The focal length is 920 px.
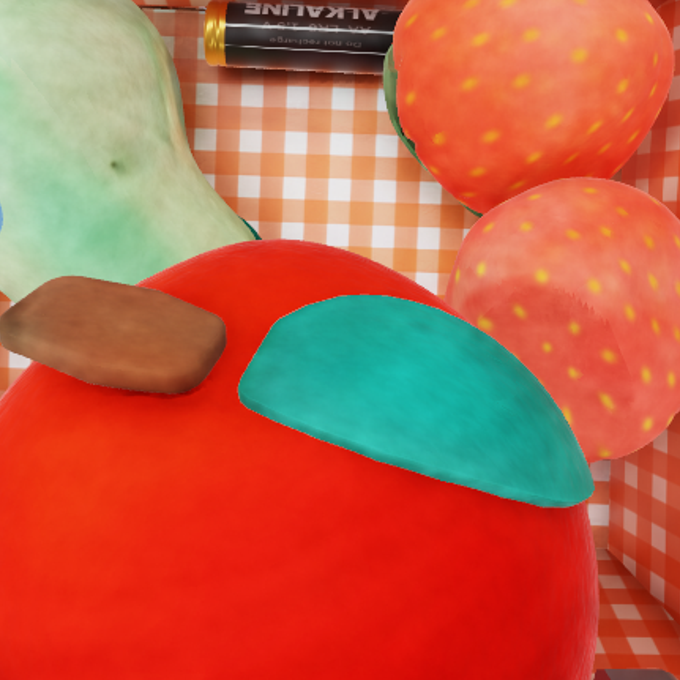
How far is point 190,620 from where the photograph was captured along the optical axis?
8.0 cm

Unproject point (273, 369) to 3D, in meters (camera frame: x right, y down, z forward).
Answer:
(-0.007, 0.003, 0.094)

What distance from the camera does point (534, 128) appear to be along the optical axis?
0.162 meters

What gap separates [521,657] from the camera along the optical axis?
0.293 ft

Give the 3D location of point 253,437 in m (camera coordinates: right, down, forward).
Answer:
(-0.008, 0.009, 0.090)

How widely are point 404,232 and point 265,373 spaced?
12.5 centimetres

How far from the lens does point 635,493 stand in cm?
21.1

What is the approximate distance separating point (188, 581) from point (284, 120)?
14.8cm

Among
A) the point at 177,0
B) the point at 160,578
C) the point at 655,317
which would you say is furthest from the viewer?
the point at 177,0

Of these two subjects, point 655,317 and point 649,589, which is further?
point 649,589

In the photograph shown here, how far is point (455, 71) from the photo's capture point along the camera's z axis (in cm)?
16.4

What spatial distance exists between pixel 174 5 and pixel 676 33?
0.364ft

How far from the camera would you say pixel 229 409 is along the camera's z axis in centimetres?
9.3

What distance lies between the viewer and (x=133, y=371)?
93 mm

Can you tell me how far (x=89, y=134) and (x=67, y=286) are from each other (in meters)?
0.063

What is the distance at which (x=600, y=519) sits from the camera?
22.2cm

